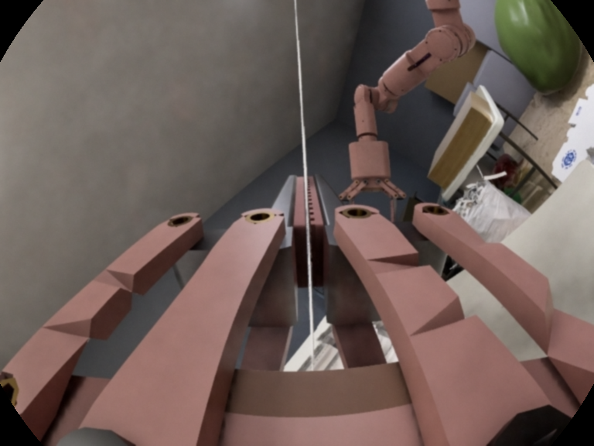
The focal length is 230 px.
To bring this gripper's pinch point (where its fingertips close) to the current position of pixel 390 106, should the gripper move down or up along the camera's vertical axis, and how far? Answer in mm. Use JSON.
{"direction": "up", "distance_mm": 280}

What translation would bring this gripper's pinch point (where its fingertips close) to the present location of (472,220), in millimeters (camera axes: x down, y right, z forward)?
(0, 792, 740)

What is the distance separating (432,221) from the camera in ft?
0.130

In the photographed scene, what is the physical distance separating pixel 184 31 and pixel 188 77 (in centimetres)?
38.3

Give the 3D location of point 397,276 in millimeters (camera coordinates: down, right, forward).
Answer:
(6, 12, 26)

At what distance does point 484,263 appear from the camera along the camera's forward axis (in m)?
0.027

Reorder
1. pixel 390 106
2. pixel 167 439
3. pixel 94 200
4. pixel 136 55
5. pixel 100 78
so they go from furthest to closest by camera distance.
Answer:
pixel 94 200 > pixel 136 55 > pixel 100 78 > pixel 390 106 > pixel 167 439

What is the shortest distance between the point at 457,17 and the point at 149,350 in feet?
1.714

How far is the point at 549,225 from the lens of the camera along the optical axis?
0.251 metres

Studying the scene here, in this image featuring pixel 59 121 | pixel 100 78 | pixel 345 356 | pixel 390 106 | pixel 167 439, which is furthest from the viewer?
pixel 100 78

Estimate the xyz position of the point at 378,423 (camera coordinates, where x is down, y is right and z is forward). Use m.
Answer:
(0.017, 0.007, 0.014)

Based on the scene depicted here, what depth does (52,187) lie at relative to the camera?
904 millimetres

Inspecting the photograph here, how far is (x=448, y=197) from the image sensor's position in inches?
45.63

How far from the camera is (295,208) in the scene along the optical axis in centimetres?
6.7

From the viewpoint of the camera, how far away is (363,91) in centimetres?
47.5

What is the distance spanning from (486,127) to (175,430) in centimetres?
132.7

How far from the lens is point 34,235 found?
0.861m

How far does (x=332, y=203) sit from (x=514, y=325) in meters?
0.428

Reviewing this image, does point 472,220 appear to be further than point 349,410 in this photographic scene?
Yes

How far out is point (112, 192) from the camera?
1.404m

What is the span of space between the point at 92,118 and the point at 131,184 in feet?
2.241

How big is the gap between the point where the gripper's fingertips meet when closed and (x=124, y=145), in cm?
181.7

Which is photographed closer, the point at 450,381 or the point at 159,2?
the point at 450,381

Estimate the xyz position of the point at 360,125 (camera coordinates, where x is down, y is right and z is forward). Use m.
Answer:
(-0.218, 0.143, 0.479)

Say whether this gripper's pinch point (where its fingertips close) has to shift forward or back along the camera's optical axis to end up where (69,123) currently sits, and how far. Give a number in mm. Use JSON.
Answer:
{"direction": "forward", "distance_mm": 715}

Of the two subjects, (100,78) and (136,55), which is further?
(136,55)

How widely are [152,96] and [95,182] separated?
746mm
